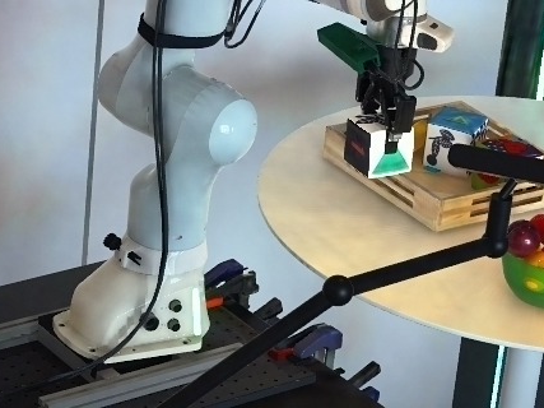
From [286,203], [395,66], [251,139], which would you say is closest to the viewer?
[251,139]

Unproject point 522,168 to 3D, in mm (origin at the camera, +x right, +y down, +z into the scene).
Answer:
(313, -44, 3082)

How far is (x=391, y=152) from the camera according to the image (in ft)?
12.36

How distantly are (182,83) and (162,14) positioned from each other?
108 mm

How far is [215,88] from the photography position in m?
3.29

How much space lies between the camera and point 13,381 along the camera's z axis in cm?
339.0

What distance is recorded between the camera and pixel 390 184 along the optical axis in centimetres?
388.4

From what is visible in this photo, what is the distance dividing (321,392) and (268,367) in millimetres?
85

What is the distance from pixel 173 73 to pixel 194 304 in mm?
332

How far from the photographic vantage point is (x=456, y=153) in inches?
122.24

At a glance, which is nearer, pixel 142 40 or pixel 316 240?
pixel 142 40

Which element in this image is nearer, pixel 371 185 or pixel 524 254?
pixel 524 254

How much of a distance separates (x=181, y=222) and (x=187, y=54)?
230 millimetres

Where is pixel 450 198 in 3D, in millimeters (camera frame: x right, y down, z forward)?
(274, -9, 3798)

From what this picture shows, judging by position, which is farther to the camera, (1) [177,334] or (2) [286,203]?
(2) [286,203]

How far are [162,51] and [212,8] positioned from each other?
0.290 feet

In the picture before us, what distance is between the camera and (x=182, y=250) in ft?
11.16

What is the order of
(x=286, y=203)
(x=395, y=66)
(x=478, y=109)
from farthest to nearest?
(x=478, y=109), (x=286, y=203), (x=395, y=66)

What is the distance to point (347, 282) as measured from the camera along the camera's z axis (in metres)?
2.92

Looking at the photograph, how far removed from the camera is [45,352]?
347.2 cm

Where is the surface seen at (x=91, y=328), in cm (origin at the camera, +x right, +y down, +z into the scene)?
(-24.9, 17.1, 340.4)

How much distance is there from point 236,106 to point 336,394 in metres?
0.46

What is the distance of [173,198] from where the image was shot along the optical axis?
335.7cm
